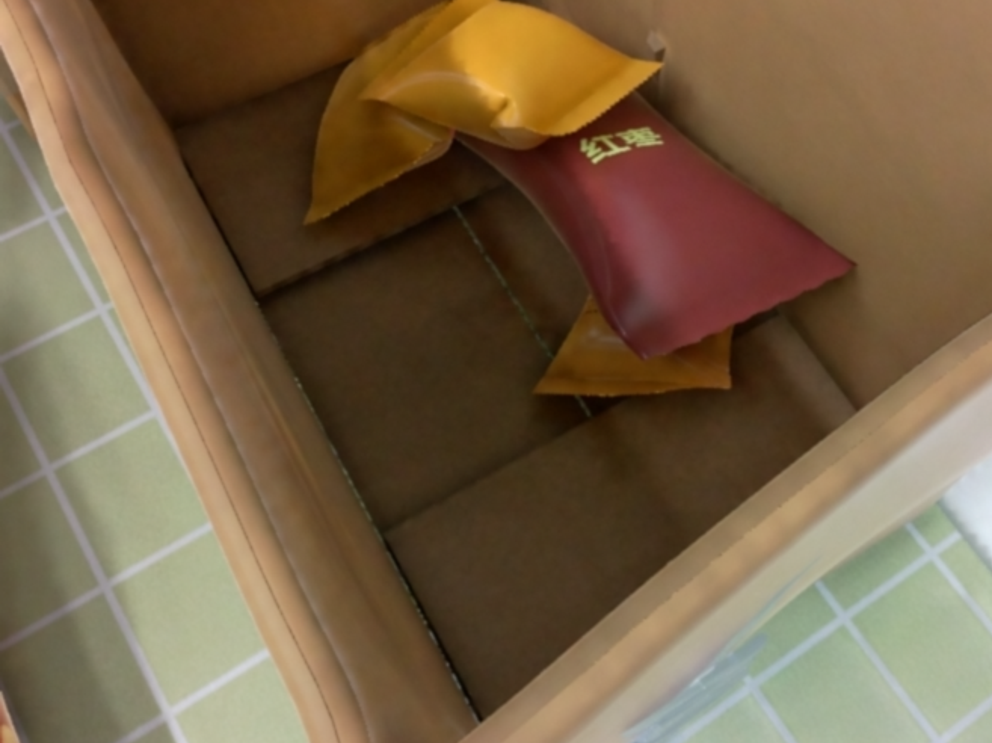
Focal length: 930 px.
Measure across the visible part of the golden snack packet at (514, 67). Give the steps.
Physical size ~ 4.8 cm
Endpoints: (484, 138), (539, 9)
Size in pixels = sqrt((539 - 484)**2 + (138 - 9)**2) = 140 px
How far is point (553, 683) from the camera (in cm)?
12.3
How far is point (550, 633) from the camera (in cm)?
29.6
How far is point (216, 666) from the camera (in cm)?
29.5
